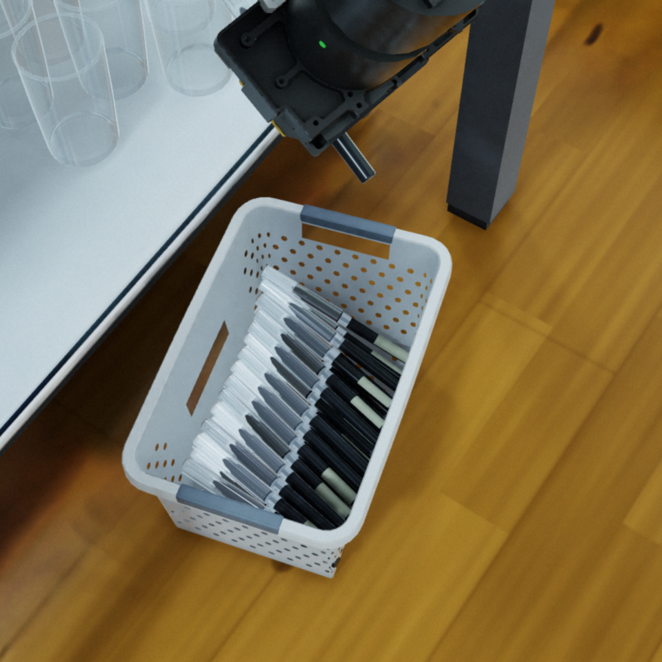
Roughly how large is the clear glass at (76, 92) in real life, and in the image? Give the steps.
Actual size ≈ 11.2 cm
Opposite edges: (45, 15), (103, 159)
Size in the image = √((103 - 45)² + (159 - 15)²) = 155 px
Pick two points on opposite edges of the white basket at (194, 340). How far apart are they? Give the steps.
Actual size ≈ 25.4 cm
Opposite edges: (222, 542), (342, 213)
Size in the image = √((342 - 222)² + (542 - 213)²) = 350 px
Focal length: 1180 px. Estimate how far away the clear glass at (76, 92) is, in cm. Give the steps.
Depth = focal length · actual size / size in the image = 1180 · 11.2 / 155 = 85.3 cm
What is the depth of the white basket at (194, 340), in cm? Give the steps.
Depth = focal length · actual size / size in the image = 1180 · 25.4 / 350 = 85.6 cm
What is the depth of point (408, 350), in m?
0.940
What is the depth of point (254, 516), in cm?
74.7
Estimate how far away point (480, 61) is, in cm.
85.2
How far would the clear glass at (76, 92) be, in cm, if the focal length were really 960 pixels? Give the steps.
Depth = focal length · actual size / size in the image = 960 · 11.2 / 155 = 69.4 cm
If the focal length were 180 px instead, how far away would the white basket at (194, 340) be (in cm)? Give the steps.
Depth = focal length · actual size / size in the image = 180 · 25.4 / 350 = 13.1 cm
